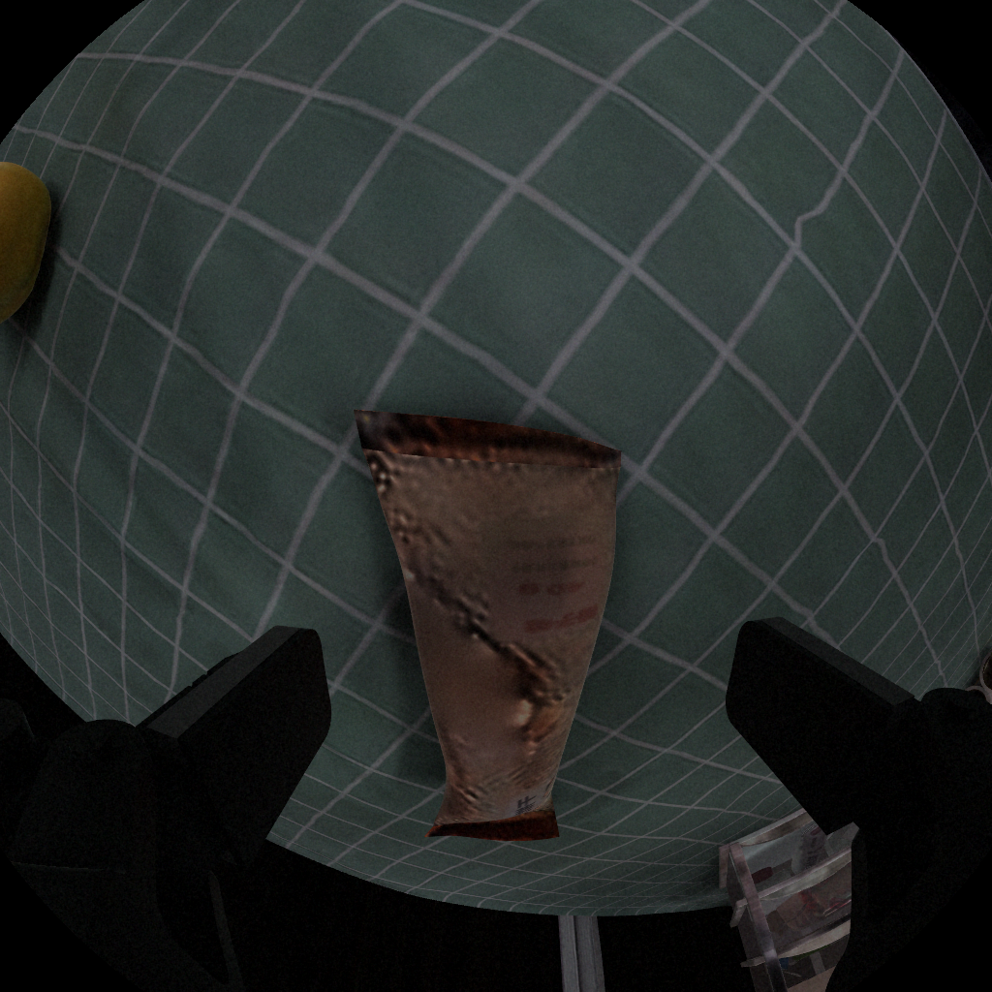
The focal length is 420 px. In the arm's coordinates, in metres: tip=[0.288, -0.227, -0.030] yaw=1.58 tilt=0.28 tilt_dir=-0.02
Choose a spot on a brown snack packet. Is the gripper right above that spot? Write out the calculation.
Brown snack packet: pixel (488, 666)
Where the gripper would land: (525, 573)
Offset right in the image ~ -0.010 m
Offset up in the image ~ -0.029 m
Image right, in the arm's axes = (cos(yaw), sin(yaw)) = (cos(1.58), sin(1.58)) = (-0.009, 1.000)
Image up, in the arm's axes = (-sin(yaw), cos(yaw)) = (-1.000, -0.009)
Move = offset right * image right + offset up * image up = -0.010 * (-0.009, 1.000) + (-0.029) * (-1.000, -0.009) = (0.029, -0.010) m
Goal = tip + move = (0.288, -0.227) + (0.029, -0.010) = (0.317, -0.237) m
Distance to move = sqrt(0.029**2 + (-0.010)**2) = 0.031 m
Lined up (within 0.02 m)? 0.031 >= 0.02, so no
